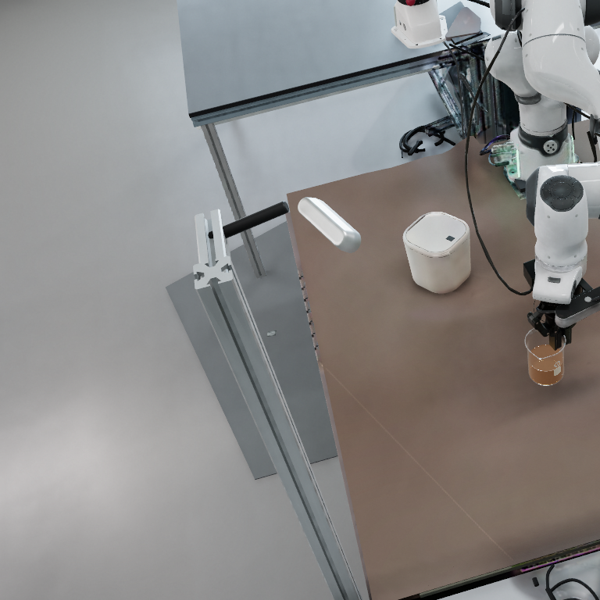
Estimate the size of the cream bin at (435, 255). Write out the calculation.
Actual span ≈ 18.4 cm
Edge pixels: (435, 211), (438, 293)
Span in the image = √((438 − 435)² + (293 − 211)²) = 82 px
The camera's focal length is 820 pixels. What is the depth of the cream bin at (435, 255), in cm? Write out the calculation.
Distance = focal length × actual span / span in the image = 820 × 18.4 / 82 = 184.0 cm
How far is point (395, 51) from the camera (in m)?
2.64
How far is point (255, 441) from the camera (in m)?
2.55
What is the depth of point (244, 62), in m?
2.73
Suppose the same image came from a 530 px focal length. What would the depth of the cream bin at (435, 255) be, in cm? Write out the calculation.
Distance = focal length × actual span / span in the image = 530 × 18.4 / 82 = 118.9 cm
